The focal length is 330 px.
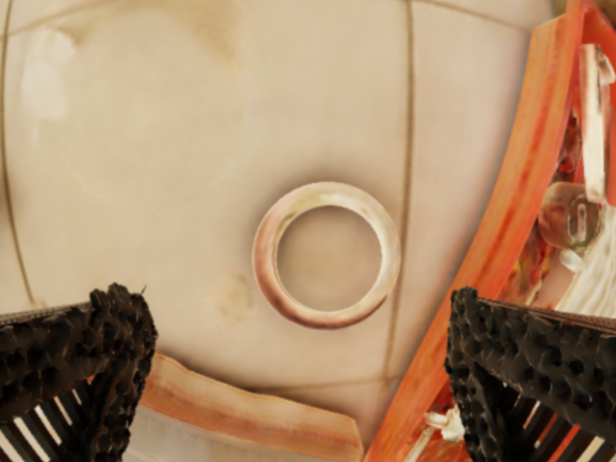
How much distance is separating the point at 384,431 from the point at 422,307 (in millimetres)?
85

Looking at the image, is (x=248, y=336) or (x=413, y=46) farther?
(x=248, y=336)

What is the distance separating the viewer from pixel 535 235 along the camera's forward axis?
14.6 cm

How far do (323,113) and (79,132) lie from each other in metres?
0.110

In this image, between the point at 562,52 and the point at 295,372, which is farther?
the point at 295,372

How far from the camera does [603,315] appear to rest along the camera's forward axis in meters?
0.123

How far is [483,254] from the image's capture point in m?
0.140

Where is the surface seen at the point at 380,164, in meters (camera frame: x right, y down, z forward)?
(0.032, -0.030, 0.140)

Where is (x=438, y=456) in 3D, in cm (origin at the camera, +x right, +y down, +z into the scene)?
(9.1, 15.5, 17.7)

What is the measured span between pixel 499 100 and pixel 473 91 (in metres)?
0.017

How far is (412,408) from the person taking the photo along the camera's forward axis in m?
0.141

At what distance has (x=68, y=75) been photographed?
0.111 metres

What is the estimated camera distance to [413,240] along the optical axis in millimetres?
152

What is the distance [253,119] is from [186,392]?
12.8 centimetres

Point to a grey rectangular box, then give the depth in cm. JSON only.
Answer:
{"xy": [191, 442], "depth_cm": 13.8}

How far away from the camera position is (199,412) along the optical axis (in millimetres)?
133

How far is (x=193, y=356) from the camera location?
15.5 centimetres

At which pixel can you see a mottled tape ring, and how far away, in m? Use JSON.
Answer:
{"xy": [279, 300], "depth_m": 0.121}

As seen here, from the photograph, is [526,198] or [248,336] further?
[248,336]
